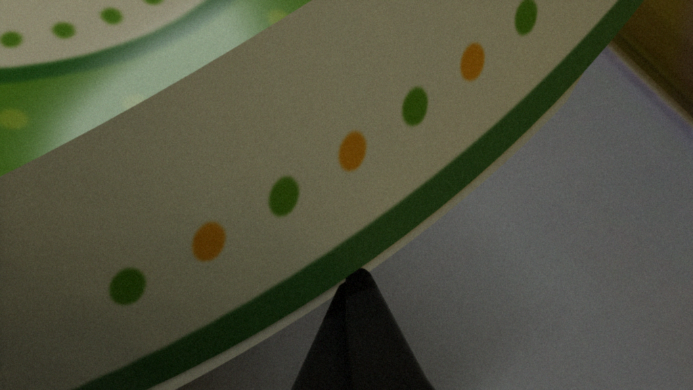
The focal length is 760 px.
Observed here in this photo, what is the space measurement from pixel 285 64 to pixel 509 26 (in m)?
0.032

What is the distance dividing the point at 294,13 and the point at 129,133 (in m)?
0.019

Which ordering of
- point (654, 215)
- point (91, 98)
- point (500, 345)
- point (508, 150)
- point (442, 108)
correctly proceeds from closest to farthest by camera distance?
point (91, 98) → point (442, 108) → point (508, 150) → point (500, 345) → point (654, 215)

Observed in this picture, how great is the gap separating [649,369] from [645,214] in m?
0.061

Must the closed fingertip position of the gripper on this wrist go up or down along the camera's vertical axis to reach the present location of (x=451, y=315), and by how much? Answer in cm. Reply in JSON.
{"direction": "down", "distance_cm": 2.6}

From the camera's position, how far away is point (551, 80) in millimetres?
101

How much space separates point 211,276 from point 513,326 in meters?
0.202

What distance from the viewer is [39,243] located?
68 millimetres

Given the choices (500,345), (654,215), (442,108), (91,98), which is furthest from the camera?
(654,215)

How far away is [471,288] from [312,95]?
0.204 m

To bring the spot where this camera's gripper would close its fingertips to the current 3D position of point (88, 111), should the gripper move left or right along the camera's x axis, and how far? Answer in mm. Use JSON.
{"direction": "left", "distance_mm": 23}

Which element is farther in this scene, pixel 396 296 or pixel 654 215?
pixel 654 215

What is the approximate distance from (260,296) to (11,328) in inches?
1.04

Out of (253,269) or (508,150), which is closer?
(253,269)

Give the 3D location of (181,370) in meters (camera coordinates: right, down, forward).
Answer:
(-0.019, 0.020, 0.087)

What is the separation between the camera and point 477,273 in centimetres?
27.4

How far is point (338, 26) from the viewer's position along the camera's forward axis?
0.075m

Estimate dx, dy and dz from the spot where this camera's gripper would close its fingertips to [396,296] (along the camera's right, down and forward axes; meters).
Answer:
(0.017, 0.019, 0.152)

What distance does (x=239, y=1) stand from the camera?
0.231ft

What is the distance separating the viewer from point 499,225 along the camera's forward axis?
28.4 centimetres

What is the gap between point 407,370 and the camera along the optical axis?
0.079 m

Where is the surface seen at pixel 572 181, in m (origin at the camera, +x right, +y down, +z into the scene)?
(0.089, -0.005, 0.296)

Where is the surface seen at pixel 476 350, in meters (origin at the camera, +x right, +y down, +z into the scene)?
(0.045, 0.053, 0.260)

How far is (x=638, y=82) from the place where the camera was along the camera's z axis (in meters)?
0.323

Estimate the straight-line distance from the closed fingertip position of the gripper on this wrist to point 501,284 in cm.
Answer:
16.9

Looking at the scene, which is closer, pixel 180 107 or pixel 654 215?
pixel 180 107

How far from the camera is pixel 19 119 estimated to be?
0.209 ft
